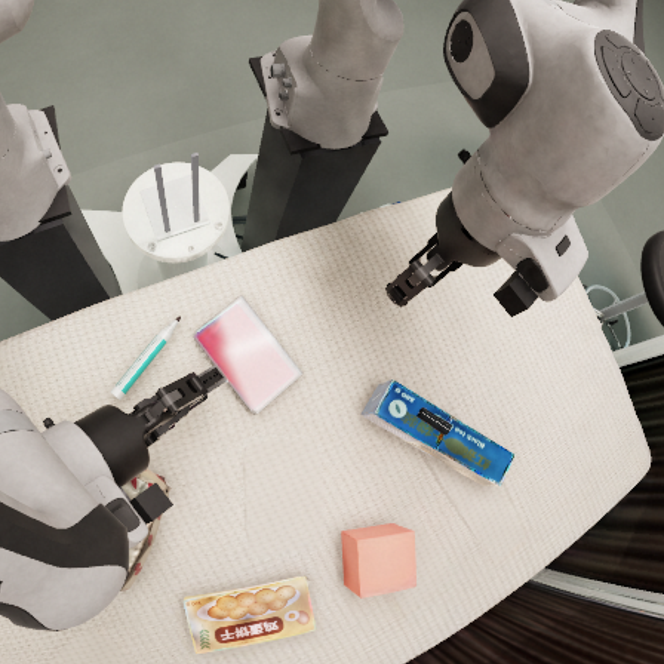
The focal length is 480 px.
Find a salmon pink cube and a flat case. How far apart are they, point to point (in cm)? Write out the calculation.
Salmon pink cube: pixel (392, 571), depth ≈ 47.5 cm
Flat case: pixel (255, 347), depth ≈ 57.9 cm
Gap in the image plane ≈ 29.8 cm
Depth gap = 57.9 - 47.5 = 10.4 cm
Straight-line distance = sqrt(gap in the image plane^2 + depth gap^2) = sqrt(29.8^2 + 10.4^2) = 31.6 cm
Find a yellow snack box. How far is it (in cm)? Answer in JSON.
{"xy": [218, 612], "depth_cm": 46.7}
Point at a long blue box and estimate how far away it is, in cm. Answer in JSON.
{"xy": [387, 406], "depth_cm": 55.1}
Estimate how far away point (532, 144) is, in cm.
25.8
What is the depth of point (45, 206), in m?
0.580
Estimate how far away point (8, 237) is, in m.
0.564
